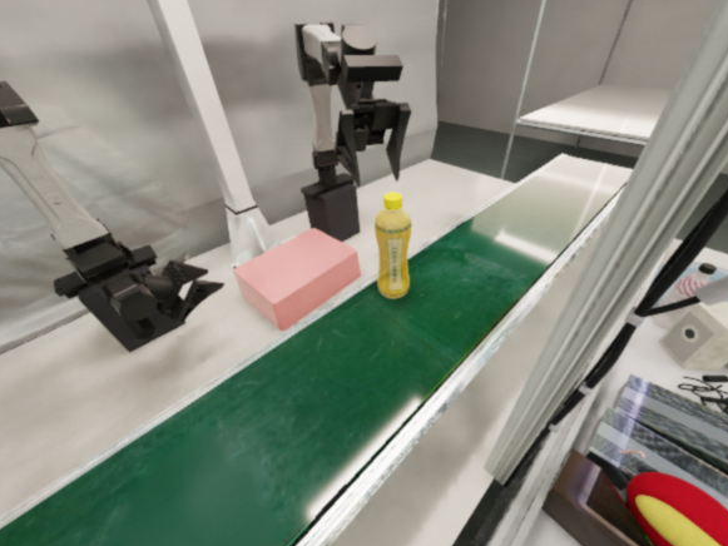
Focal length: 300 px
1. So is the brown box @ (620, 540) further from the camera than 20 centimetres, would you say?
Yes.
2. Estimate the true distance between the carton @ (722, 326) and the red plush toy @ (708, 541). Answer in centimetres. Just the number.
51.3
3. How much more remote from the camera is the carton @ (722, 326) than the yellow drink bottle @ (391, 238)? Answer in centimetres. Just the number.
13.2
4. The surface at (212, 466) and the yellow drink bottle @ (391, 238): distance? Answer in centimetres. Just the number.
41.8
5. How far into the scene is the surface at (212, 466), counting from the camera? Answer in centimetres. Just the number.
41.0
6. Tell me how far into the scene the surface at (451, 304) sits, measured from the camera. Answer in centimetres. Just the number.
59.5
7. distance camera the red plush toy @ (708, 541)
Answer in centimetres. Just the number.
38.7
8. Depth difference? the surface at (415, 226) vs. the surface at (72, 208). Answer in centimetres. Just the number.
70.6
